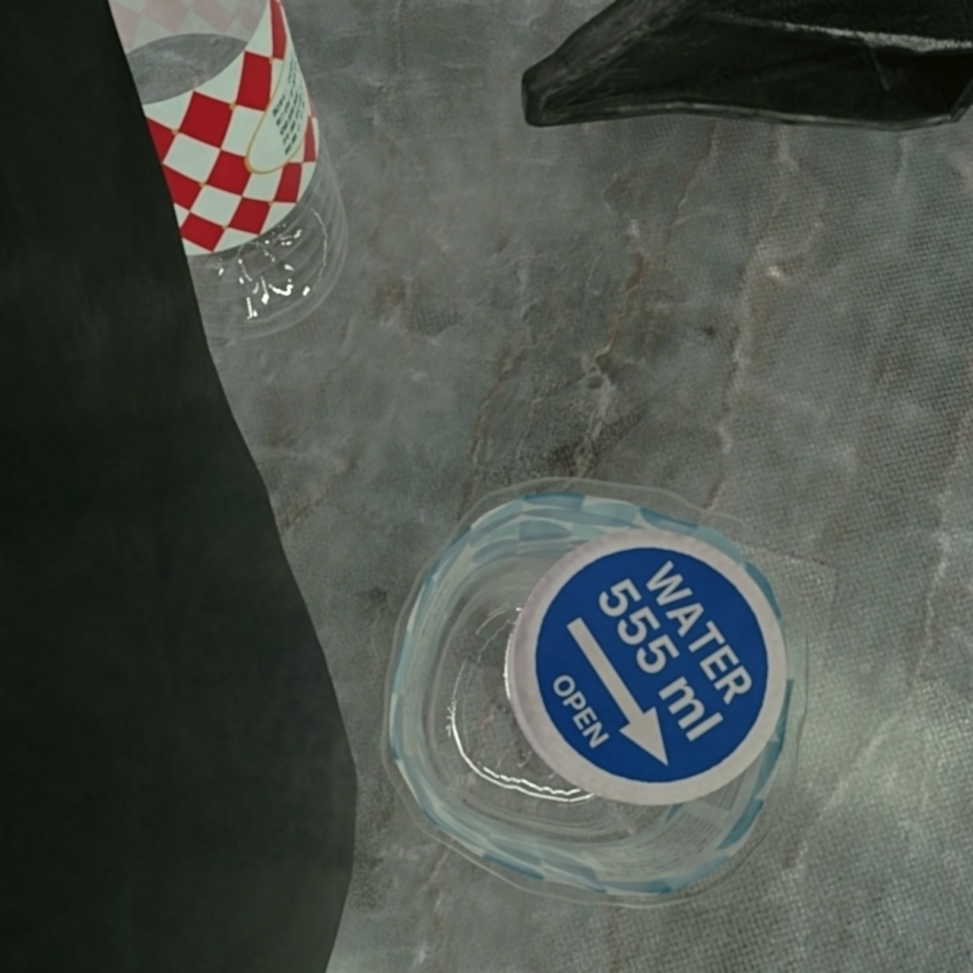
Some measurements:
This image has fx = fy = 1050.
To line the gripper up with the spot at pixel (793, 422), it should move 76 millimeters right and 7 millimeters up.
To center on the spot at pixel (892, 314), the arm must translate right.
From the fingertips, the distance to the spot at pixel (600, 788) comes to 17 millimeters.
Counting only the direction the gripper points, the spot at pixel (793, 422) is ahead of the jaw tips by 225 millimeters.
The approach depth from the fingertips to the spot at pixel (892, 314) is about 238 millimeters.
